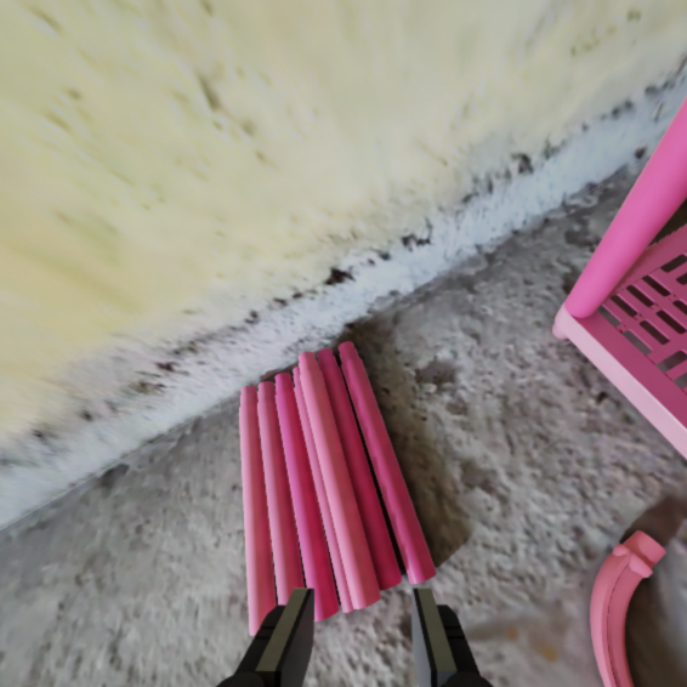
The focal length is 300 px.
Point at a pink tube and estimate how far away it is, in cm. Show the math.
Position in the image: (392, 481)
Edges: (344, 342), (424, 581)
Apparent span = sqrt((424 - 344)^2 + (581 - 342)^2) = 252 px
Real span ≈ 24.2 cm
Depth = focal length * real span / apparent span = 300 * 24.2 / 252 = 28.8 cm
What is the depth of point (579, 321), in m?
0.264
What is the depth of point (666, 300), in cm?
25.2
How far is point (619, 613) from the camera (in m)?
0.220
